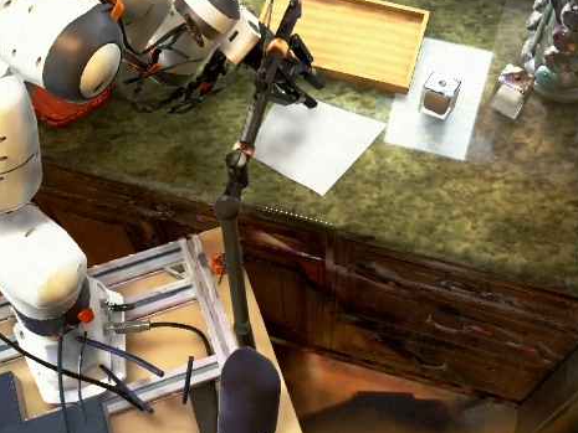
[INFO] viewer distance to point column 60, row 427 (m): 1.39
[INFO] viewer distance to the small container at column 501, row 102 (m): 1.57
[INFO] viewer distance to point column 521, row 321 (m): 1.68
